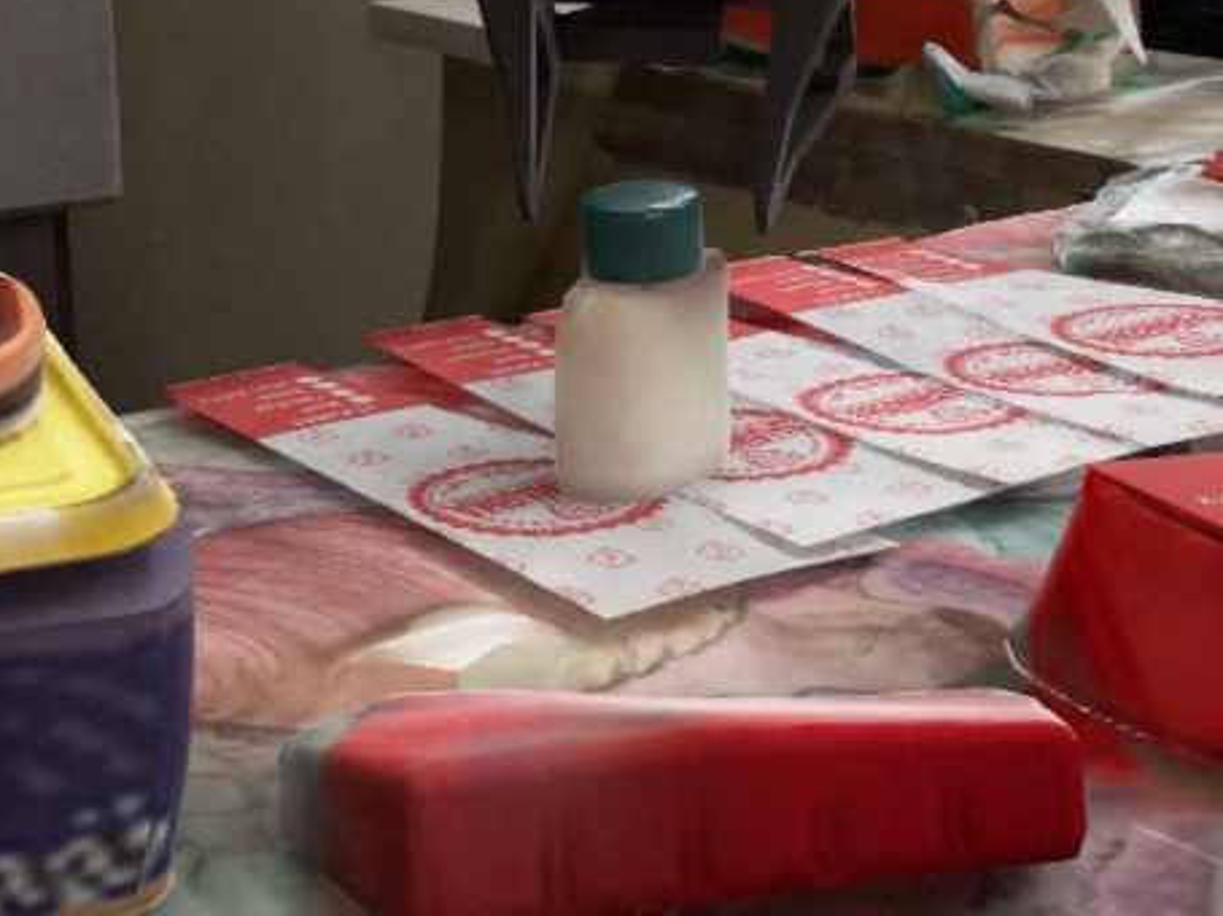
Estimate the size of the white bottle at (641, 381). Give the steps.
Real size ≈ 6.4 cm
Edge pixels: (641, 285), (641, 500)
Size in the image = 500 − 285 = 215 px
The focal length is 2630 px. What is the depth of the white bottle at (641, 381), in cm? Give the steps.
Distance from the camera = focal length × real size / size in the image = 2630 × 6.4 / 215 = 78.3 cm
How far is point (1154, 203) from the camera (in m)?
1.111
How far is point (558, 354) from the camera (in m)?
0.765
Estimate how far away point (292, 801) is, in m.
0.569
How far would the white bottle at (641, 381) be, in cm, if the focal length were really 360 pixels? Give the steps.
Distance from the camera = focal length × real size / size in the image = 360 × 6.4 / 215 = 10.7 cm
